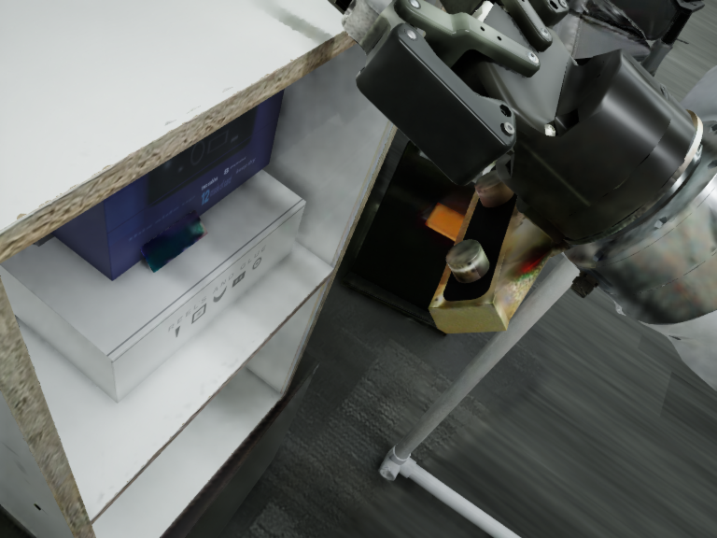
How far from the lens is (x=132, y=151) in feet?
0.579

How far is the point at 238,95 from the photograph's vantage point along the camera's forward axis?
0.208 meters

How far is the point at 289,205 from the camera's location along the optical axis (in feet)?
1.611

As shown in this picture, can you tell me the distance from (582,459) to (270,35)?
57.55 inches

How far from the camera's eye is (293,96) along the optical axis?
451 millimetres

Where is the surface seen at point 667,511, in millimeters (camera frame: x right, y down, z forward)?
(763, 599, 1419)

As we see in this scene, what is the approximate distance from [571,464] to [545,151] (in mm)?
1379

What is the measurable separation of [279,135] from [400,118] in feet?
0.954

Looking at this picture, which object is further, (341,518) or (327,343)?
(327,343)

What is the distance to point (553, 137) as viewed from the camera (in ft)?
0.752

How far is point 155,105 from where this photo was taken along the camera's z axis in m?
0.191

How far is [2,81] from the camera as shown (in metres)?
0.179

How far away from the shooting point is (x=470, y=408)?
1.435 metres

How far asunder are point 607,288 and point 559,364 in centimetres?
142.3

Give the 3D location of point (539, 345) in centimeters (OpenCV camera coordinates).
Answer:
(50.9, 21.4, 161.7)

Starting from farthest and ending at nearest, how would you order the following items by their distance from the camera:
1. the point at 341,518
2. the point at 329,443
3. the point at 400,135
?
the point at 400,135 → the point at 329,443 → the point at 341,518

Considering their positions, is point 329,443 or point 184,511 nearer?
point 184,511
